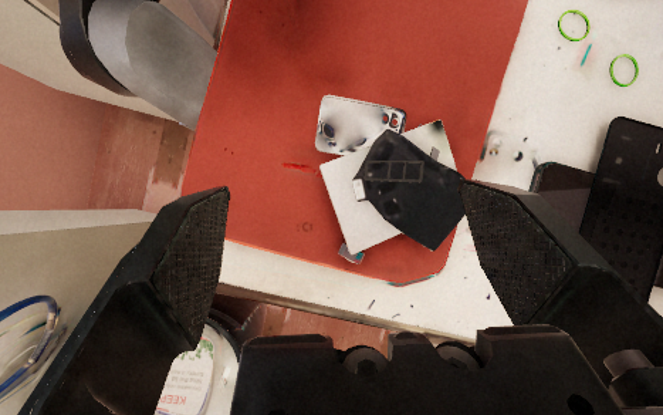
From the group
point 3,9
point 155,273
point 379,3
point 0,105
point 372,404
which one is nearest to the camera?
point 372,404

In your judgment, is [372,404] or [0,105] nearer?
[372,404]

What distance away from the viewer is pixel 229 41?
21.2 cm

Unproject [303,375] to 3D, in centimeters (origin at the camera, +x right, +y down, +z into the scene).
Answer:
(-0.3, 1.6, 2.5)

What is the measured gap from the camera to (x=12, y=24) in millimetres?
483

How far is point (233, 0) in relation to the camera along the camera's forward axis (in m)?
0.21

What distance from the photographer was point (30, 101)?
93.0cm

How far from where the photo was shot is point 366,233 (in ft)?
0.64

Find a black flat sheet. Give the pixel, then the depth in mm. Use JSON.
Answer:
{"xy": [411, 211], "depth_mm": 193}

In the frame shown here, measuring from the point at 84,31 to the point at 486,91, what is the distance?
36.0cm

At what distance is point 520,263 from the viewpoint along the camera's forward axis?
0.241ft

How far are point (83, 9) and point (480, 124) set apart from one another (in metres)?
0.36

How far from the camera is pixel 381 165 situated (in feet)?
0.63

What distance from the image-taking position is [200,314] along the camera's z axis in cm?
7.5

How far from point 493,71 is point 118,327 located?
0.869 feet

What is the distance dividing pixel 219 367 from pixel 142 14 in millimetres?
532

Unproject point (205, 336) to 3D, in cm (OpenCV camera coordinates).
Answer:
(-24.3, 25.2, 53.8)

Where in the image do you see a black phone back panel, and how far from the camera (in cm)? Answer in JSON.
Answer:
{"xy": [631, 161], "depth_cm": 22.5}

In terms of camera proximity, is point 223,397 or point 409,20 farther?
point 223,397

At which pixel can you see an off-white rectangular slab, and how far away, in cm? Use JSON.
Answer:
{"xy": [358, 222], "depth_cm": 19.4}
